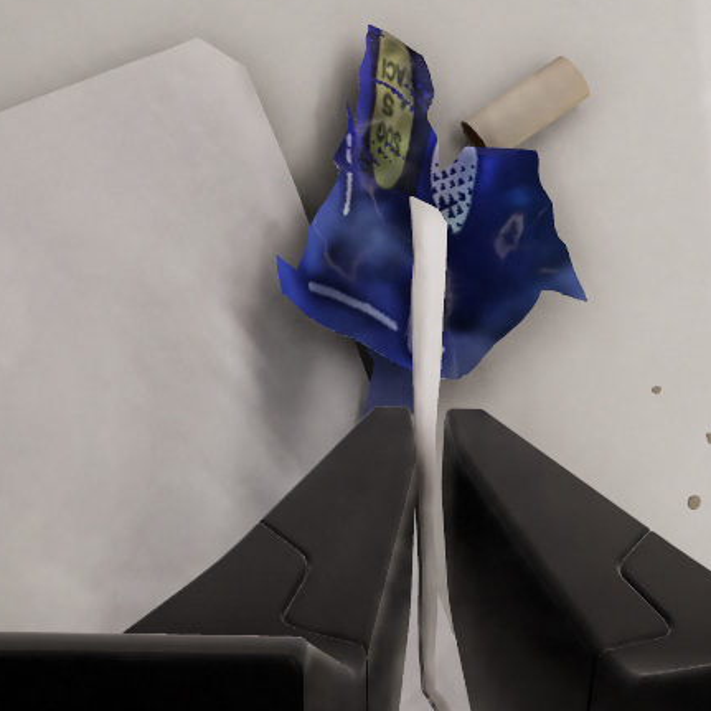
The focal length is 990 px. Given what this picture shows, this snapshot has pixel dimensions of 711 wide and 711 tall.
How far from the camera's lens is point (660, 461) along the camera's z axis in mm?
155

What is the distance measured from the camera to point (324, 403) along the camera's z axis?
0.15m

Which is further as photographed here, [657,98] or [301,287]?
[657,98]

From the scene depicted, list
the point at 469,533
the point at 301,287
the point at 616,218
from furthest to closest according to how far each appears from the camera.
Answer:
the point at 616,218, the point at 301,287, the point at 469,533

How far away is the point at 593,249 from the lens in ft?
0.53

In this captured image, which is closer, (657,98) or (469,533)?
(469,533)

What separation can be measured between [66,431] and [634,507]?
0.284ft

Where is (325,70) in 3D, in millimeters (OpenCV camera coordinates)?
(-5, -48, 165)

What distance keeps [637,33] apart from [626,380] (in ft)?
0.20

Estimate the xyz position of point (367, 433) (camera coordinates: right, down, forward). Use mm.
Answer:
(1, 8, 98)

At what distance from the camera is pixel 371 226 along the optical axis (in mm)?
147

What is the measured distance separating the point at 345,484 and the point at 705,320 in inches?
3.78

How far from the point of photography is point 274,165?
0.509ft

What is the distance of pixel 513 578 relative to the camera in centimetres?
7.6

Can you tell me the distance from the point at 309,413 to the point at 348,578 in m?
0.08

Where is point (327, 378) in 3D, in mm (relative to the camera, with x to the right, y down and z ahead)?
(-4, 4, 151)

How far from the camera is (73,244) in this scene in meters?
0.15

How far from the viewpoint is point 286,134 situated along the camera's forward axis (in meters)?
0.16

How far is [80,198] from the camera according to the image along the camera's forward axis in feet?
0.50

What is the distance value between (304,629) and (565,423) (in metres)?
0.10

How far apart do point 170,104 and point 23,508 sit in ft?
0.21

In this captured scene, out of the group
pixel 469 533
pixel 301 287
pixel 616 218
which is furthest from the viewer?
pixel 616 218

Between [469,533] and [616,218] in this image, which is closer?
[469,533]
